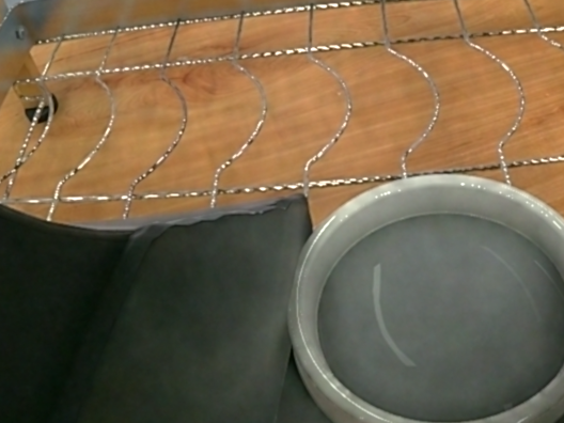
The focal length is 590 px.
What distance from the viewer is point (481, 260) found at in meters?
0.11

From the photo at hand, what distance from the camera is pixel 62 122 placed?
1.175ft

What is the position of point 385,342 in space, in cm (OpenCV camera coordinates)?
(1.8, 2.4, 10.4)

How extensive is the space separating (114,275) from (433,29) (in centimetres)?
33.3

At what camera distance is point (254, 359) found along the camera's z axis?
0.286 feet

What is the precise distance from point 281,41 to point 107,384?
33.8 cm

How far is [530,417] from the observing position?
82 mm

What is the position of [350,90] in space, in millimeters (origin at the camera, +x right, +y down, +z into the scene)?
(38, -68, 326)

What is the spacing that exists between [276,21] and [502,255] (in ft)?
0.99

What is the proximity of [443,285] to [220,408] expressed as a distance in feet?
0.17

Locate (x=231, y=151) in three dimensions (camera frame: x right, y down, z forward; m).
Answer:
(-0.027, -0.032, 0.316)

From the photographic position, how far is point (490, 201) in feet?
0.38

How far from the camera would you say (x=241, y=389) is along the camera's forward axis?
8.2 centimetres

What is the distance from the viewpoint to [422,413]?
9.5 cm

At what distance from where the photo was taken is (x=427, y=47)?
336mm

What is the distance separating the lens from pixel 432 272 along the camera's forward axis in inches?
4.37
